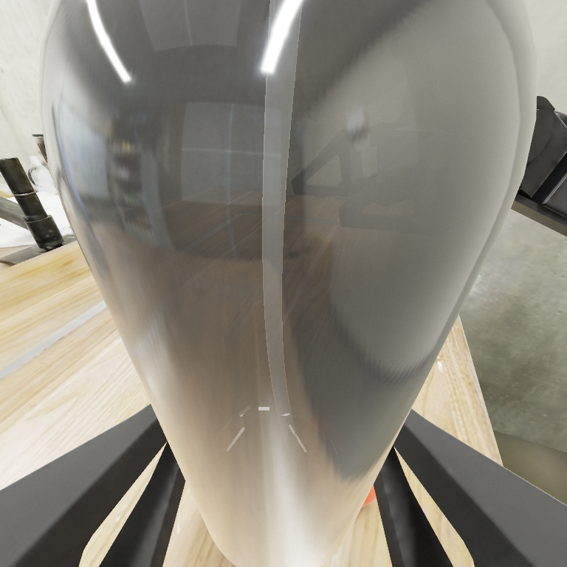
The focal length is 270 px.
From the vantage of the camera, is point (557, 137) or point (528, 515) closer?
point (528, 515)

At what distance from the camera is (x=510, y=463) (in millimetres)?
985

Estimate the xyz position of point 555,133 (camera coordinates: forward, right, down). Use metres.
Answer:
(0.232, 0.238, -0.131)

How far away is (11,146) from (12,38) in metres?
0.48

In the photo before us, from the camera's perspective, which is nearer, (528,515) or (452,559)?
(528,515)

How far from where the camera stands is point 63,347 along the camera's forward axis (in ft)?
1.02

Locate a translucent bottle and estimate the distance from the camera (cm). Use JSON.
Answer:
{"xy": [46, 187], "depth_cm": 104.3}

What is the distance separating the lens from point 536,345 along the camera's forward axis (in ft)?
2.81

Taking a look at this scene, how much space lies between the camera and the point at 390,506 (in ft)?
0.25

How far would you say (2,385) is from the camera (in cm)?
26.9

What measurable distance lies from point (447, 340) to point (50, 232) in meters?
0.76

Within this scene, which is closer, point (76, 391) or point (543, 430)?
point (76, 391)

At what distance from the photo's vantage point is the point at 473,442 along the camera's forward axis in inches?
8.59

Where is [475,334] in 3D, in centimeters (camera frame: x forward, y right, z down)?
(91.1, 65.7, 17.3)

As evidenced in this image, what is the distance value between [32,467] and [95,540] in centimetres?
8.4

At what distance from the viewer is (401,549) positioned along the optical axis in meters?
0.07

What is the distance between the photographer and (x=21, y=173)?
51.4 centimetres

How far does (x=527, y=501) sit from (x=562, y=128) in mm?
325
